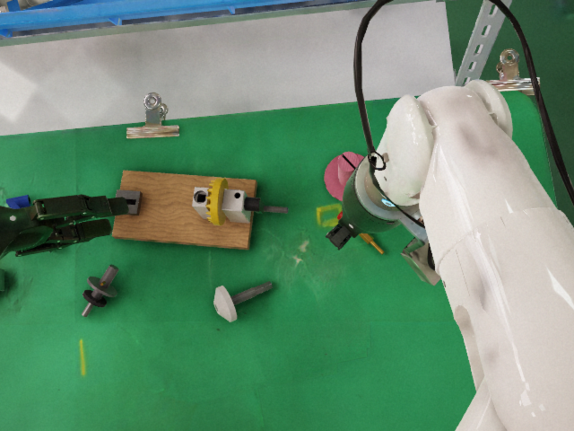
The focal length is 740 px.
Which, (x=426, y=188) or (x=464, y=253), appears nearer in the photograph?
(x=464, y=253)

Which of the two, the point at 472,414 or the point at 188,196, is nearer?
the point at 472,414

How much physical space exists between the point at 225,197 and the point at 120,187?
0.177m

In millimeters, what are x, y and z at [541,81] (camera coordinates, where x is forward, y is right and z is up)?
(1901, 650, 343)

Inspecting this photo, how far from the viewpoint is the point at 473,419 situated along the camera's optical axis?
42.3 cm

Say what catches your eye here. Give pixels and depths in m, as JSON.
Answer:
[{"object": "wheel", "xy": [216, 219], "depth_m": 0.943}, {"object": "silver binder clip", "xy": [157, 117], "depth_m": 1.066}, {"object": "spindle", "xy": [93, 300], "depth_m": 0.979}, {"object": "light grey disc", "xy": [228, 303], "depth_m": 0.943}]

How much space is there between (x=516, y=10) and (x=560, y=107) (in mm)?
291

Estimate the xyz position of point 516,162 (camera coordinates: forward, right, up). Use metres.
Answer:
(0.474, 0.146, 0.034)

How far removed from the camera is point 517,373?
40.3 centimetres

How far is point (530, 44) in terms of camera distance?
1.930m

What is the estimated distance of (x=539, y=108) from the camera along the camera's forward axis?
1.837ft

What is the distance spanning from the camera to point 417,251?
2.539ft

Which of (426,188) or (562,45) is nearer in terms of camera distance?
(426,188)

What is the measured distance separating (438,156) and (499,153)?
1.51 inches

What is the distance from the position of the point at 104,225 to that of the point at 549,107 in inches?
51.63

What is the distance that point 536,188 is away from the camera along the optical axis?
46.7cm

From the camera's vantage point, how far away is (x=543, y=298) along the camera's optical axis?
1.359 feet

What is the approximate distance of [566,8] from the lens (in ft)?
6.387
